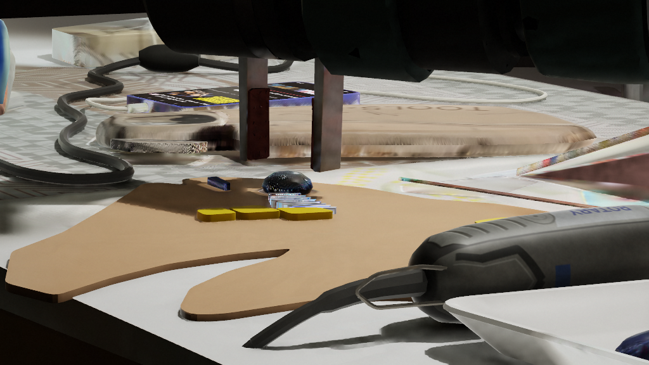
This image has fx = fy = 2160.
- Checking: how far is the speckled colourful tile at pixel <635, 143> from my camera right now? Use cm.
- 129.3 centimeters.
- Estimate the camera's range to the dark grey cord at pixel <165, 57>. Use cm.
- 178.0 centimeters.
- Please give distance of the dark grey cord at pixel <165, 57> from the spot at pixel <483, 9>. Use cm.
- 124.9 centimeters.
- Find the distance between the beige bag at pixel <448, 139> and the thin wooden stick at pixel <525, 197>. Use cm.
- 14.5 centimeters.
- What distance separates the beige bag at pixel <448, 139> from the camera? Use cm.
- 137.0 centimeters.
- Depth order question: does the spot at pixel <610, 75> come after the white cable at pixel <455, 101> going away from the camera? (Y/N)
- N.
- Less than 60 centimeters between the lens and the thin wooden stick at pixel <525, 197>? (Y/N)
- N.
